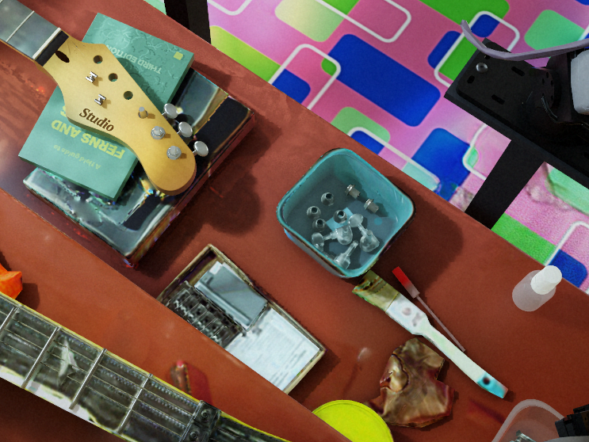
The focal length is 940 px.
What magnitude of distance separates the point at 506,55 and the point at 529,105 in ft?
0.349

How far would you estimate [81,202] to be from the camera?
0.915 meters

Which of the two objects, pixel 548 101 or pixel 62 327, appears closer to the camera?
pixel 62 327

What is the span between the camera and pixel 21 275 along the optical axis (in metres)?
0.642

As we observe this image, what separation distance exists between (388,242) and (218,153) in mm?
192

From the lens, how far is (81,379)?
572mm

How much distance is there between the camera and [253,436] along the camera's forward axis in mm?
575

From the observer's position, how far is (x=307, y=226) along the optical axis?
0.948 meters

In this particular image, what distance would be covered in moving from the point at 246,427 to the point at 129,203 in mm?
398

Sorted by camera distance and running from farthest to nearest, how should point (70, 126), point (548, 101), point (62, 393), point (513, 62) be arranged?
point (513, 62), point (70, 126), point (548, 101), point (62, 393)

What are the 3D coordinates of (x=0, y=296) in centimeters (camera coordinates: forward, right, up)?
(58.4, -18.4, -4.7)

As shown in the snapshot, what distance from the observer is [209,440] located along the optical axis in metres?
0.569

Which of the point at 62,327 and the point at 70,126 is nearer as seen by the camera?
the point at 62,327

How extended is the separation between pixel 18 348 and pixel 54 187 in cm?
36.7

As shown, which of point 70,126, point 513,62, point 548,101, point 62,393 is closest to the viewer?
point 62,393

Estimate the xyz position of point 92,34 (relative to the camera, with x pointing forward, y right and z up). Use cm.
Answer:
(96.2, -20.7, 19.1)

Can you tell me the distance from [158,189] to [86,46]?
0.165m

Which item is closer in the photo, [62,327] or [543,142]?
[62,327]

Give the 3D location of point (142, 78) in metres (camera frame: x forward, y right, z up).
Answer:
(0.947, -0.154, 0.144)

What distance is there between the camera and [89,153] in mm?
919

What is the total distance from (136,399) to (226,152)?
0.429 metres

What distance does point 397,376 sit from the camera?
2.934 feet

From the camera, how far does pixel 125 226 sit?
0.909 metres
